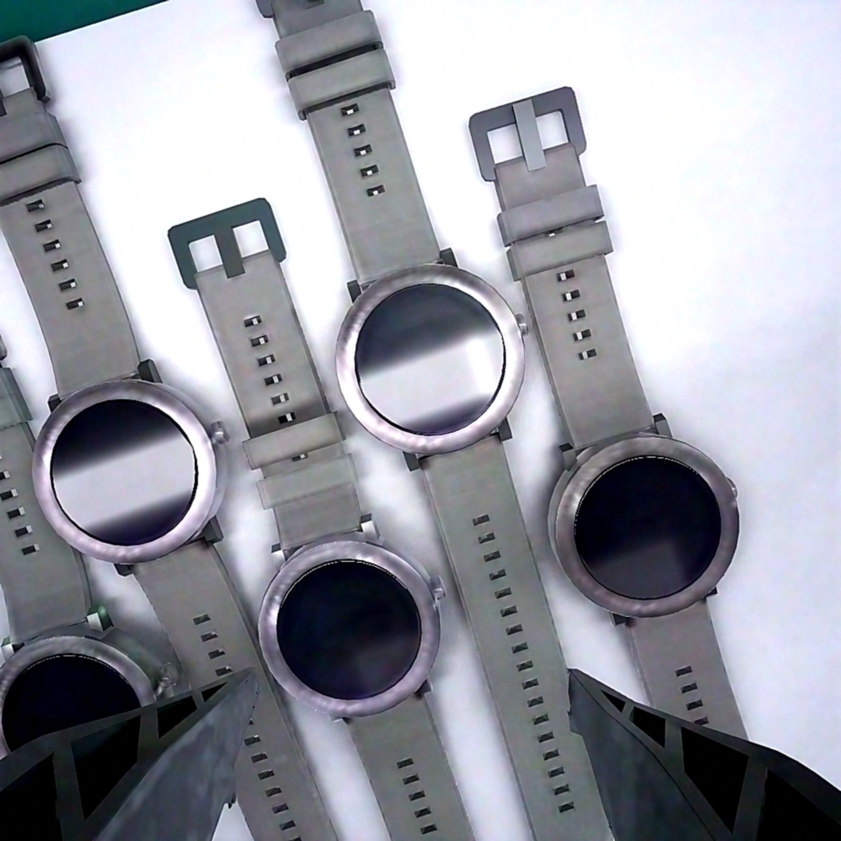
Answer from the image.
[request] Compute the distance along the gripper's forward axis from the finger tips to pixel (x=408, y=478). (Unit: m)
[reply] 0.063 m ahead.
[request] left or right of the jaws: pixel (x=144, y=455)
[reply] I'd say left.
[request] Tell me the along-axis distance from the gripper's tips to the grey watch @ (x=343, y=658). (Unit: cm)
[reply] About 4.9 cm, forward only.
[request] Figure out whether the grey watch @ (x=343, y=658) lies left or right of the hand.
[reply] That's left.
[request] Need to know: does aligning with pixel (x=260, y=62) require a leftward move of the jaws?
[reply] Yes
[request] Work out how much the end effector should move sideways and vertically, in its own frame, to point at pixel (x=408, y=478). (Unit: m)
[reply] The in-plane displacement from the gripper axis to pixel (x=408, y=478) amounts to 0.002 m to the left and 0.031 m up.
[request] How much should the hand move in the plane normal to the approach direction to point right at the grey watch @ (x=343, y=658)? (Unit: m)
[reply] Move 0.019 m to the left and 0.013 m down.
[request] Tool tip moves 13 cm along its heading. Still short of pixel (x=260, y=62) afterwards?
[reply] No
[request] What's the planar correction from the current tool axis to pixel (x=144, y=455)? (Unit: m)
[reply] The alignment correction needed for pixel (x=144, y=455) in the gripper's frame is 0.068 m to the left and 0.039 m up.
